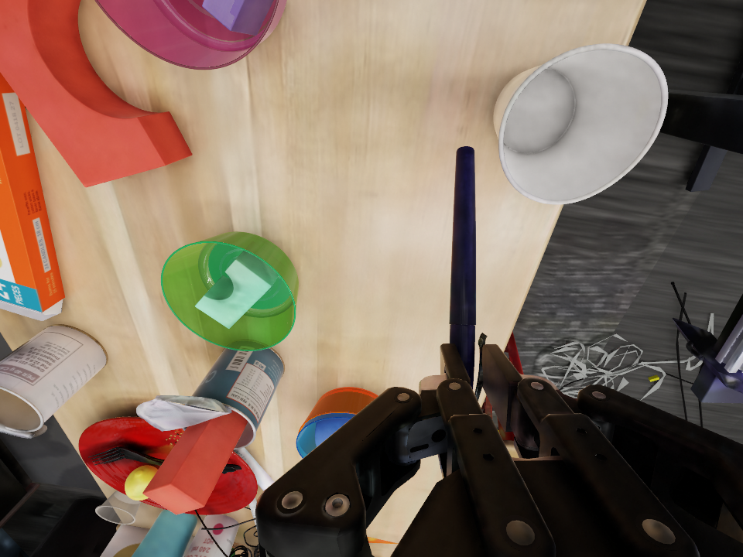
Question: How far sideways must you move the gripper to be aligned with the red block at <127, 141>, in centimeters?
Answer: 22.7 to the left

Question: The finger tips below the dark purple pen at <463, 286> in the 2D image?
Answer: yes

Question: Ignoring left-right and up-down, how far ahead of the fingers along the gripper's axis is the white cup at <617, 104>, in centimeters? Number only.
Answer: 6.7

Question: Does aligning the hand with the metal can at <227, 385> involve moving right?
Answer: no

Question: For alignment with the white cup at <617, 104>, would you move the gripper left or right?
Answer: right

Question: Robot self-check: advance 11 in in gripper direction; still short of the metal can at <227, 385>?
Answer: no

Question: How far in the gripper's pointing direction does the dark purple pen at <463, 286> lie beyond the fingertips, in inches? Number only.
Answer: 0.2

